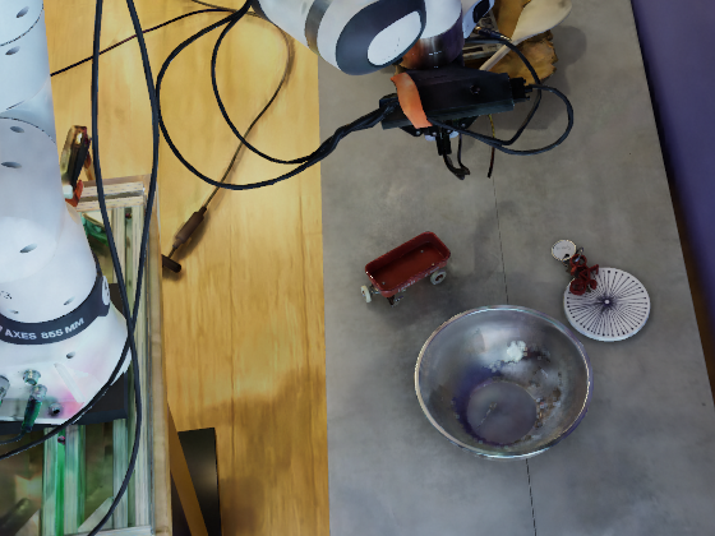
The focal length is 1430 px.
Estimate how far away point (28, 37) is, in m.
1.172
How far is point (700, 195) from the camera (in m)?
1.734
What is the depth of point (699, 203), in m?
1.744
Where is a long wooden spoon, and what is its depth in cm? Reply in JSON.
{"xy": [527, 23], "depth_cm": 193.6}
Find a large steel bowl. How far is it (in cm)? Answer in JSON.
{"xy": [513, 341], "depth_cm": 166.1}
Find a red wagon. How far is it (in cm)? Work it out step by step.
Pixel: (402, 275)
Edge pixels: (362, 294), (447, 248)
Apparent span = sqrt((447 - 362)^2 + (294 - 248)^2) = 97 px
True span ≈ 11.7 cm
Depth = focal length * true span / apparent span = 1430 * 11.7 / 97 = 172.5 cm
